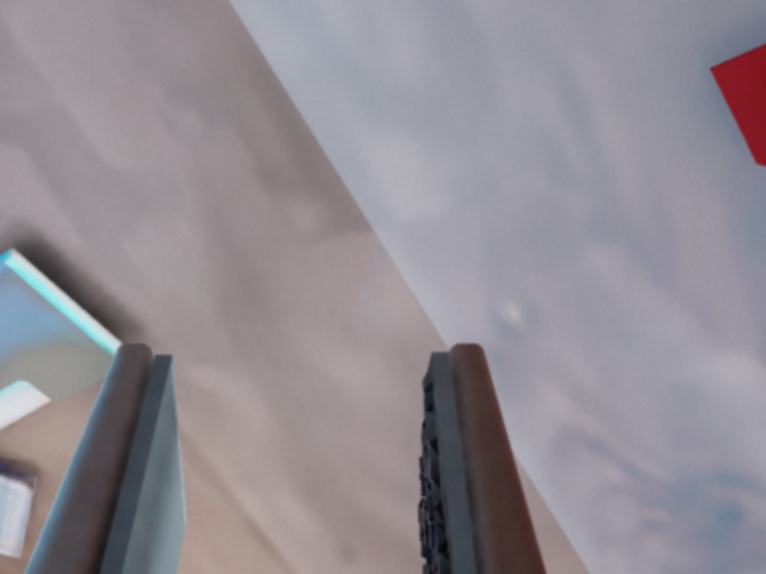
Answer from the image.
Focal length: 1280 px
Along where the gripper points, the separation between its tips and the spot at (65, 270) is 0.025 meters.
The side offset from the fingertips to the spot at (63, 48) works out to 0.027 meters to the left.
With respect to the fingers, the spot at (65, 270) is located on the left.
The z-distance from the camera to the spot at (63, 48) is 0.148 meters.
